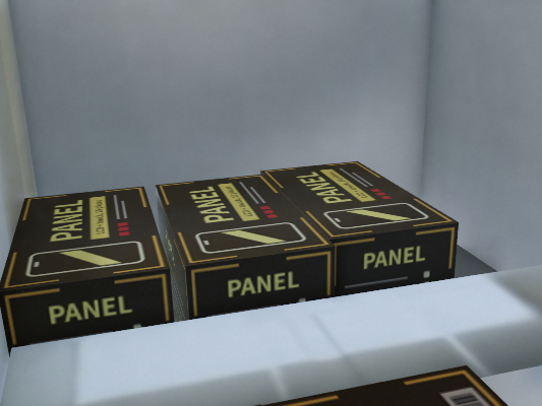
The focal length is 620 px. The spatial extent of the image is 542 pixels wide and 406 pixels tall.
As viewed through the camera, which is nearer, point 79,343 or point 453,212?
point 79,343

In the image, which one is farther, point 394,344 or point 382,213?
point 382,213

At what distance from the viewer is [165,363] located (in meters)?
0.32

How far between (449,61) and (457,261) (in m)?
0.19

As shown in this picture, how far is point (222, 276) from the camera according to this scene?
0.36 m

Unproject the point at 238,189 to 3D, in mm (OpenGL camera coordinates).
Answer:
(-26, 11, -486)

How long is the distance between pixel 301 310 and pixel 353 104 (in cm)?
31.4

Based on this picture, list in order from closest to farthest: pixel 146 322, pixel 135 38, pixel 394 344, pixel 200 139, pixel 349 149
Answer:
1. pixel 394 344
2. pixel 146 322
3. pixel 135 38
4. pixel 200 139
5. pixel 349 149

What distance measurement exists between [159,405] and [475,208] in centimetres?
39.5

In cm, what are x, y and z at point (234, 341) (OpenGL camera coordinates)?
(-2.0, -7.5, -33.4)

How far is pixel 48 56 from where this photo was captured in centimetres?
53.4

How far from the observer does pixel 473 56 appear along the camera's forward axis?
558 mm

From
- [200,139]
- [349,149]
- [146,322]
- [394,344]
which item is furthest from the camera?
[349,149]

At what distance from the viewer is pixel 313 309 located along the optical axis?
0.37m

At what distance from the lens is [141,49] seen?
0.55 meters

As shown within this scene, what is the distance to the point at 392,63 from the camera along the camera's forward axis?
624 millimetres

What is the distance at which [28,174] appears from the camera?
20.54 inches

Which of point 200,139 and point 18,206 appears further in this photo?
point 200,139

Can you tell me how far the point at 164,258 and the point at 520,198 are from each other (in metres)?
0.31

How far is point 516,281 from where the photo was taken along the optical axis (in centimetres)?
39.5

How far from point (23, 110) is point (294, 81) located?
0.817ft

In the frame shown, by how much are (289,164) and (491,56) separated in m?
0.21

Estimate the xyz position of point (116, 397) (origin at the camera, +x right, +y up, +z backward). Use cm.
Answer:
(-7.3, -9.1, -29.0)
